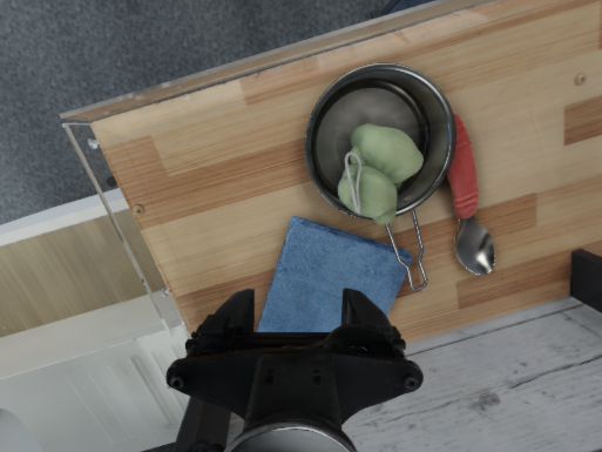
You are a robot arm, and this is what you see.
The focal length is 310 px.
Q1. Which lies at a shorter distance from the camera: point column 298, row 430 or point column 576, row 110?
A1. Point column 298, row 430

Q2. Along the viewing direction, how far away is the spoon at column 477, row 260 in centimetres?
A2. 25.6 centimetres

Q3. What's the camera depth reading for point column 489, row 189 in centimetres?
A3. 24.5 centimetres

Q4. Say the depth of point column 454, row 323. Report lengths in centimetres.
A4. 28.0 centimetres

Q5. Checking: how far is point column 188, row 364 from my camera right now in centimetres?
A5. 11.7 centimetres

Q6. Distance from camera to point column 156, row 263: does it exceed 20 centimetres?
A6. Yep

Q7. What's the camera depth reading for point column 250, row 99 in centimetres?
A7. 21.2 centimetres

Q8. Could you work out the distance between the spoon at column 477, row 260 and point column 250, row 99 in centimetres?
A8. 22.0 centimetres

